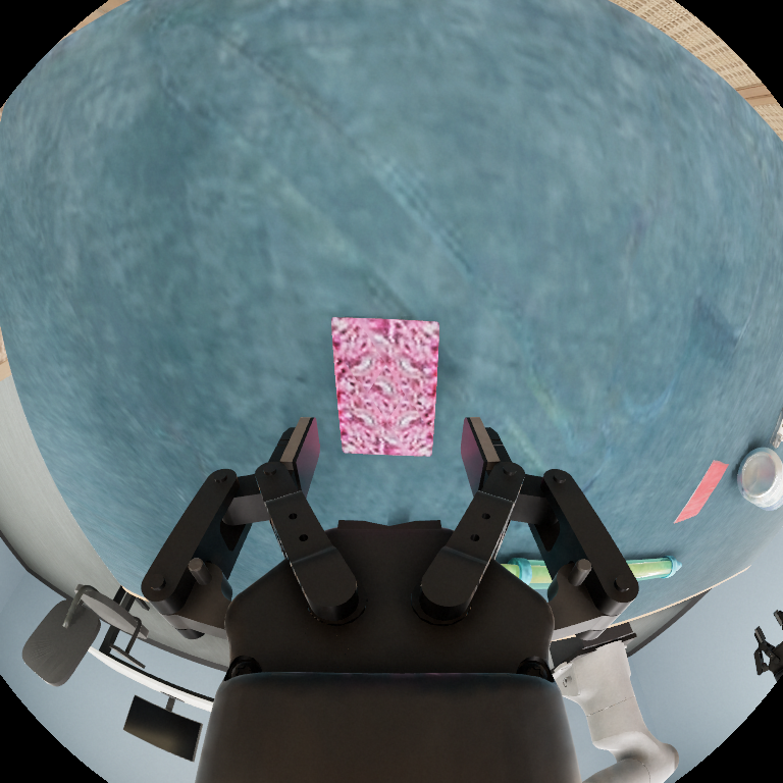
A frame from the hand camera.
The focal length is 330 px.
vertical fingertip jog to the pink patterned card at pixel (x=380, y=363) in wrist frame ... Up 2.2 centimeters.
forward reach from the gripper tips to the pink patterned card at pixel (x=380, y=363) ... 3.6 centimeters.
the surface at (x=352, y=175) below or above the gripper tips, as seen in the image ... Above.
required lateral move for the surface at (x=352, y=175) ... Left.
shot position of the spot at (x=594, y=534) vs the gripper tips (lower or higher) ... Lower.
